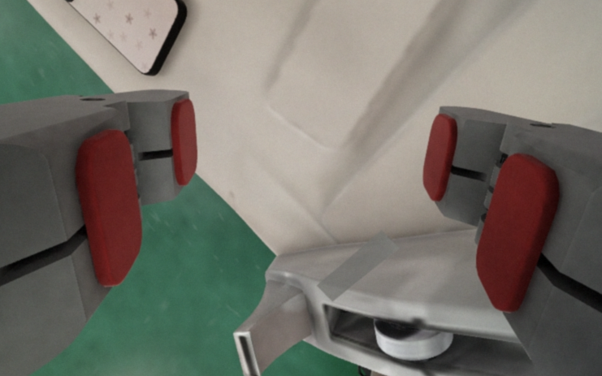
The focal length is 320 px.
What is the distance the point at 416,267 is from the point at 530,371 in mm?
75

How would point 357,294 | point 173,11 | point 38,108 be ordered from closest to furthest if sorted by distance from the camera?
point 38,108 → point 357,294 → point 173,11

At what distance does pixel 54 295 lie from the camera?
0.052 meters

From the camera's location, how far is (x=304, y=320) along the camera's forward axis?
24.8 centimetres

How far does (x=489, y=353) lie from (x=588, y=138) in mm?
160

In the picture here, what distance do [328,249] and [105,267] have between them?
223 mm

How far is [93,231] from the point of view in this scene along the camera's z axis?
0.189ft

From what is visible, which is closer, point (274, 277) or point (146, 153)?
point (146, 153)

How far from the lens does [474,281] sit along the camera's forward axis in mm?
181

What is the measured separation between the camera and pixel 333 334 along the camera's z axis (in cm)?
23.4

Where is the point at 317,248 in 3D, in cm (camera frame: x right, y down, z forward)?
(1.5, 5.4, 28.3)

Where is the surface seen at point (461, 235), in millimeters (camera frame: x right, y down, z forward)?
(116, 34, 231)

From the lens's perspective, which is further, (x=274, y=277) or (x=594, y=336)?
(x=274, y=277)

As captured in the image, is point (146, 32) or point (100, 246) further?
point (146, 32)

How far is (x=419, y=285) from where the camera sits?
0.192 metres

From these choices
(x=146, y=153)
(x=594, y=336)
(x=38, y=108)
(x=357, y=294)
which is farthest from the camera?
(x=357, y=294)

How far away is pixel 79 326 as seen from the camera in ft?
0.186

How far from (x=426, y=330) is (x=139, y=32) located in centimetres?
32.4

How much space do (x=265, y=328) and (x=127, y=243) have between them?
180 millimetres

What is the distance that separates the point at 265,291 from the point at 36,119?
228 mm

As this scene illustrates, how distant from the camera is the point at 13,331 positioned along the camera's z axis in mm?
48

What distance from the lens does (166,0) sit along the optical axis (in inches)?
10.55

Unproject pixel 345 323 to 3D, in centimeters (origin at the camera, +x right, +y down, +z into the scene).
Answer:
(3.4, 10.4, 24.4)
